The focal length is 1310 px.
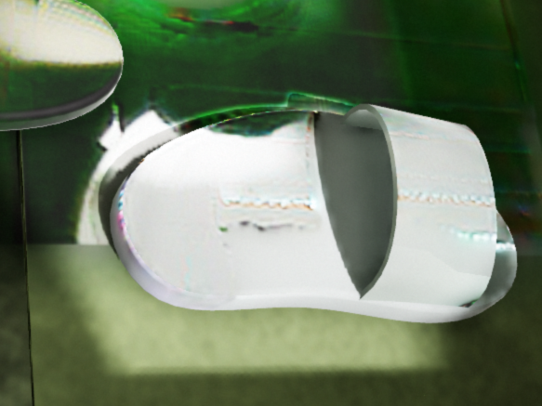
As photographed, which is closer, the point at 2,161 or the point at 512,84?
the point at 2,161

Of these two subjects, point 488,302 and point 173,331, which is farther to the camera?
point 488,302

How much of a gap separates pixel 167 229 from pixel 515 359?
19.7 centimetres

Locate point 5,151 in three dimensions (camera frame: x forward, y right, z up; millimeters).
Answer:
(609, -124, 24)

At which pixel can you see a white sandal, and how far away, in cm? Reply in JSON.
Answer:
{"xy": [381, 248], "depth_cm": 64.3}

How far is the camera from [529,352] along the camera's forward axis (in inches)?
26.57

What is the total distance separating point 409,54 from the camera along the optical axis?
0.73m

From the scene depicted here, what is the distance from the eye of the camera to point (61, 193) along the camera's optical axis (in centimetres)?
60.7

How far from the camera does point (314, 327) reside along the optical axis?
630mm

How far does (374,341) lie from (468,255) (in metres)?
0.06

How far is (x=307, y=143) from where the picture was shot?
0.65 meters

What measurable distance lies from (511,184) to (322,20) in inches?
5.40

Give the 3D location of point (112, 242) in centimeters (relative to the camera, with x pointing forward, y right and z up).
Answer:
(60.7, -7.4, -1.8)

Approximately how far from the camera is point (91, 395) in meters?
0.57

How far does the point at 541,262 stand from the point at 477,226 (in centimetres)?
9.2

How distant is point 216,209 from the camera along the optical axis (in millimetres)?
615

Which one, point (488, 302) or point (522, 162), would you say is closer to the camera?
point (488, 302)

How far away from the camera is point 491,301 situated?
65.8 cm
